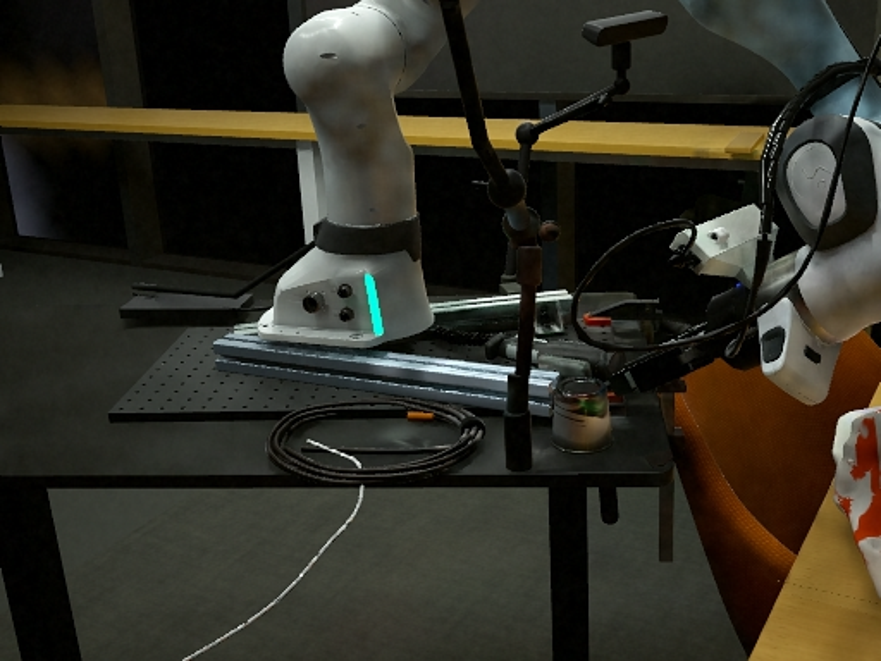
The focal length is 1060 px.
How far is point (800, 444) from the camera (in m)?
1.534
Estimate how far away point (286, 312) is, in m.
1.319
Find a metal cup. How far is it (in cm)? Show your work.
Location: (582, 429)
Edge pixels: (582, 377), (582, 454)
Size in the image = 454 - 377 = 77 px
Actual size ≈ 8.4 cm
Depth = focal length × actual size / size in the image = 1060 × 8.4 / 77 = 115.6 cm
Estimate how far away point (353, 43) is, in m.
1.134
